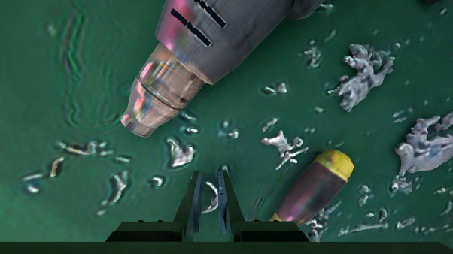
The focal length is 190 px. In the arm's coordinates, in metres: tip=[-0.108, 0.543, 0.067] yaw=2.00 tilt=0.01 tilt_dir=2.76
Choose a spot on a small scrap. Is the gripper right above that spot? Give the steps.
Small scrap: at (443, 126)
Where the gripper would land: (210, 179)
Gap right in the image ≈ 0.190 m
Gap up in the image ≈ 0.047 m
Image right, in the arm's axes = (cos(yaw), sin(yaw)) = (cos(2.00), sin(2.00)) = (-0.416, 0.909)
Image up, in the arm's axes = (-sin(yaw), cos(yaw)) = (-0.909, -0.416)
Move = gap right × image right + gap up × image up = 0.190 × (-0.416, 0.909) + 0.047 × (-0.909, -0.416) = (-0.122, 0.153) m
Goal = tip + move = (-0.108, 0.543) + (-0.122, 0.153) = (-0.230, 0.696) m
Length of the move = √((-0.122)² + 0.153²) = 0.196 m
Lined up (within 0.02 m)? 0.196 ≥ 0.02, so no
